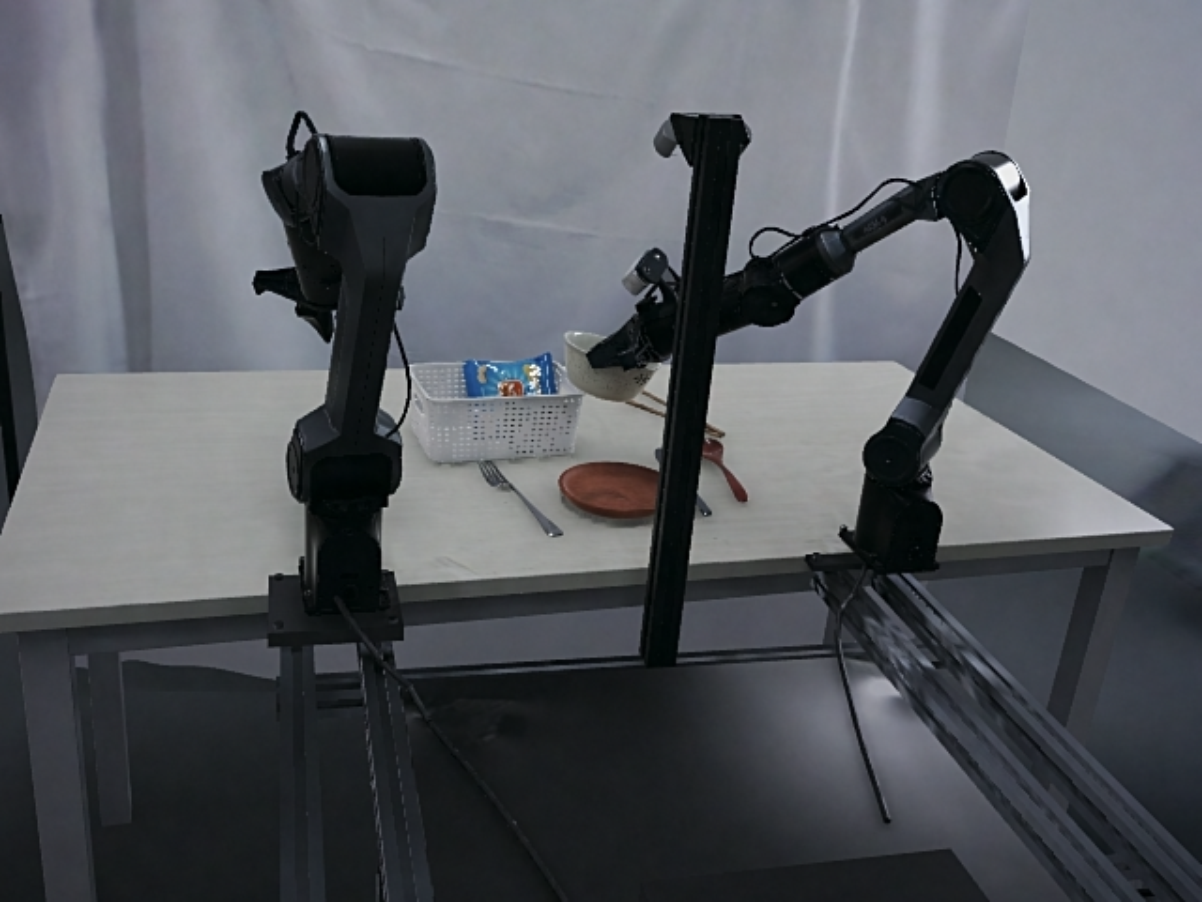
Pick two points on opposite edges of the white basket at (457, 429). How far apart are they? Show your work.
Real span ≈ 22.5 cm
Edges: (411, 413), (579, 411)
Span in pixels = √((579 − 411)² + (413 − 411)²) = 168 px
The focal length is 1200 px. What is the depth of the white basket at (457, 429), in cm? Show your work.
Distance = focal length × real span ÷ span in pixels = 1200 × 22.5 ÷ 168 = 160.7 cm
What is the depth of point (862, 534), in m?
1.319
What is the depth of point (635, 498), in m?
1.461
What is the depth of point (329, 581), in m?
1.098
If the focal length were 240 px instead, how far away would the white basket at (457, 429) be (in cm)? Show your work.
Distance = focal length × real span ÷ span in pixels = 240 × 22.5 ÷ 168 = 32.1 cm
